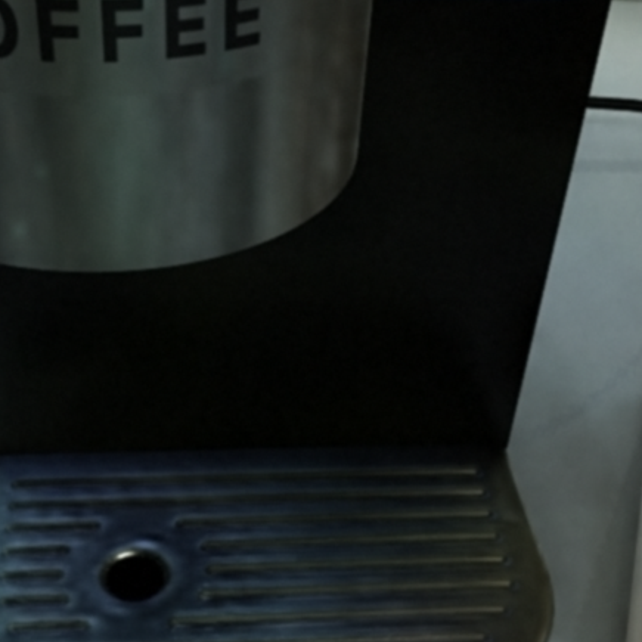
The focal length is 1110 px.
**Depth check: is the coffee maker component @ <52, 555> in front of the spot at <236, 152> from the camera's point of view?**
No.

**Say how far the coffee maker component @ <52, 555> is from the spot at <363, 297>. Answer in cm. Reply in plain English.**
About 13.6 centimetres apart.

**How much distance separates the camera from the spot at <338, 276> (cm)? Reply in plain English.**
Maybe 37.0 centimetres.

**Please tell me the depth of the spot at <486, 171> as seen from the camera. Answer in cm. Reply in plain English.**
It's 35.3 centimetres away.

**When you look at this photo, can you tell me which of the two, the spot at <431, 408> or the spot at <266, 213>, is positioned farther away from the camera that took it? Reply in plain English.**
The spot at <431, 408>, I'd say.

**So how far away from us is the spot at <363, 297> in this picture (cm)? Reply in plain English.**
The spot at <363, 297> sits about 37.6 centimetres away.

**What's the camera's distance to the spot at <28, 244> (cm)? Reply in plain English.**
The depth is 21.4 centimetres.

